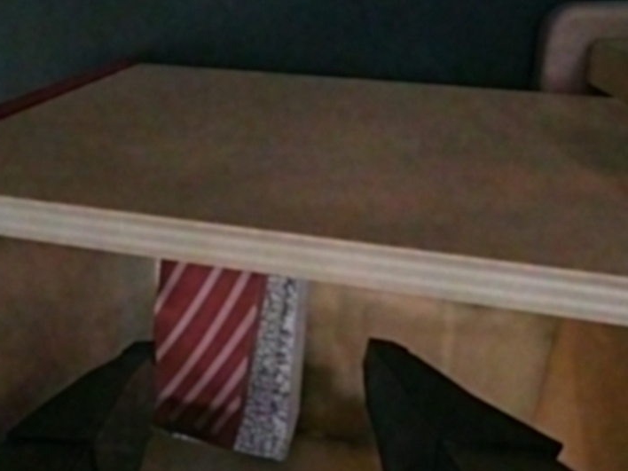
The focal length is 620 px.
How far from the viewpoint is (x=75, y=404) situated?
0.324 feet

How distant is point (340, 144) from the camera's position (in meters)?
0.099

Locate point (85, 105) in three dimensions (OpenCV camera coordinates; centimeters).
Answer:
(-4.3, -2.5, 11.2)

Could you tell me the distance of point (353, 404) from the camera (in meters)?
0.181

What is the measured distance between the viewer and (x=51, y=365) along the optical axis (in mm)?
119

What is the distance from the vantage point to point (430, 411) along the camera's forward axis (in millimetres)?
101

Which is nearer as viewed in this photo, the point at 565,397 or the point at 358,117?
the point at 358,117

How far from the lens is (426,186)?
0.274 feet

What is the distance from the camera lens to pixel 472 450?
0.092 meters

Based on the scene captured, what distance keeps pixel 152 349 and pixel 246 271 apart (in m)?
0.027

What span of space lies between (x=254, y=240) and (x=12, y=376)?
0.065 metres

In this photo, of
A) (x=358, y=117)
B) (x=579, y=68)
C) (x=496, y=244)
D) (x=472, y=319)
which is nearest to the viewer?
(x=496, y=244)

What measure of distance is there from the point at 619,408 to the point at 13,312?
106 mm

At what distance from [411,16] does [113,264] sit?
9.1cm

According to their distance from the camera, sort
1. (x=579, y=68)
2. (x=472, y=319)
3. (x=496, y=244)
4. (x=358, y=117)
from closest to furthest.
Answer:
(x=496, y=244), (x=358, y=117), (x=579, y=68), (x=472, y=319)

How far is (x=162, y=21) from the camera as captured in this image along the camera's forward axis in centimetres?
15.0

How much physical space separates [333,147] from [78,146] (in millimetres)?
39

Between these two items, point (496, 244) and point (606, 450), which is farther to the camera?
point (606, 450)

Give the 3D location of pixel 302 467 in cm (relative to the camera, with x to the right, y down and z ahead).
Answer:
(-0.4, 6.4, 17.7)

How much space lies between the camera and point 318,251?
68 millimetres

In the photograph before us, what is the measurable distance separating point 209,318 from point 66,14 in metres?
0.086

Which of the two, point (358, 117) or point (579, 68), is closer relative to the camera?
point (358, 117)

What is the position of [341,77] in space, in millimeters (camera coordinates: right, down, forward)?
(7, -40, 153)
